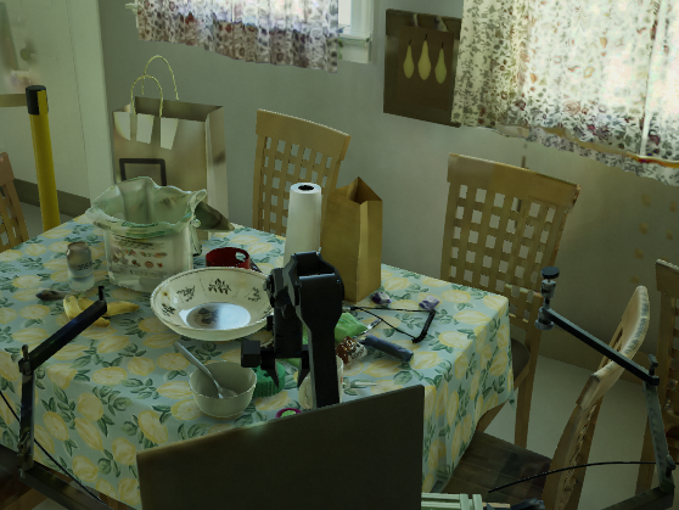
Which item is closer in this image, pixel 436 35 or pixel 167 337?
pixel 167 337

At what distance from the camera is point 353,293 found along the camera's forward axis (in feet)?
7.94

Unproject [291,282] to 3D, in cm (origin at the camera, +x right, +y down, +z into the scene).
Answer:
(-7.8, 4.5, 150.2)

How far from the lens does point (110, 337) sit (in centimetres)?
225.2

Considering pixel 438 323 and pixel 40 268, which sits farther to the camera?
pixel 40 268

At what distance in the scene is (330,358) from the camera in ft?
4.94

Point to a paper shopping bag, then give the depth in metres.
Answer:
(189, 158), 2.678 metres

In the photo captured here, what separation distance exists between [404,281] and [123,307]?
0.76 meters

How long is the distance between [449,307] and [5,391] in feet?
3.70

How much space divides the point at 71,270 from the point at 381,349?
0.86 m

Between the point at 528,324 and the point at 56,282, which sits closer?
the point at 56,282

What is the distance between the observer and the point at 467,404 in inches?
91.44

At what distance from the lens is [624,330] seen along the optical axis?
2087 millimetres

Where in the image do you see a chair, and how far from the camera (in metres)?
[466, 172], 2.884 metres

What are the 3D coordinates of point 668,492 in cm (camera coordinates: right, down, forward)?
(48.8, 35.2, 141.0)

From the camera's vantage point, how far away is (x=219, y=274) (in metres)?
2.44

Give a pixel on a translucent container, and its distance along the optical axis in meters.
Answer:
[140, 245], 2.386 meters

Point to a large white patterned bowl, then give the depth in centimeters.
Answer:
(228, 293), 242.3 centimeters

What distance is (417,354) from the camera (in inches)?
87.14

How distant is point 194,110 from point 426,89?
1.03m

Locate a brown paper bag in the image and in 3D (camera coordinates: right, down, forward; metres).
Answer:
(357, 223), at (0.044, -0.079, 2.331)

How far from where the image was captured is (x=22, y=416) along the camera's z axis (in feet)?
4.97
